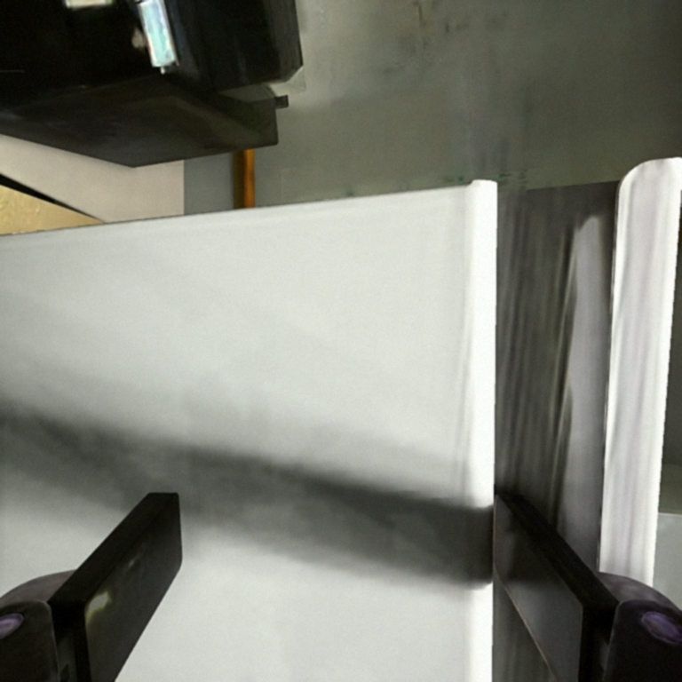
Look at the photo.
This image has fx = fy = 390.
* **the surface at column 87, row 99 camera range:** 58.6 centimeters
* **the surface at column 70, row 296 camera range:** 11.6 centimeters
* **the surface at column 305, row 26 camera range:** 112.8 centimeters
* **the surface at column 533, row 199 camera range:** 9.3 centimeters
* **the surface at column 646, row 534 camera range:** 8.3 centimeters
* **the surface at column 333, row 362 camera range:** 9.6 centimeters
